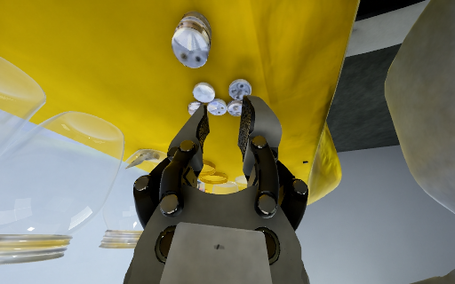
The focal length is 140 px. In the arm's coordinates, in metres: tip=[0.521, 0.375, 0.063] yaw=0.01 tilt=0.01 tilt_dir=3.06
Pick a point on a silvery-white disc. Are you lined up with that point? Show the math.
Silvery-white disc: pixel (244, 86)
Going straight down, the gripper lands at: (226, 75)
Error right in the image ≈ 0.021 m
Error up in the image ≈ -0.009 m
Image right, in the arm's axes = (cos(yaw), sin(yaw)) = (cos(0.01), sin(0.01)) = (1.000, 0.010)
Image up, in the arm's axes = (-sin(yaw), cos(yaw)) = (-0.010, 1.000)
Move = error right × image right + error up × image up = 0.021 × (1.000, 0.010) + (-0.009) × (-0.010, 1.000) = (0.021, -0.009) m
New position = tip + move = (0.521, 0.375) + (0.021, -0.009) = (0.542, 0.366) m
Length of the move = √(0.021² + (-0.009)²) = 0.023 m
Lined up (within 0.02 m)? 0.023 ≥ 0.02, so no
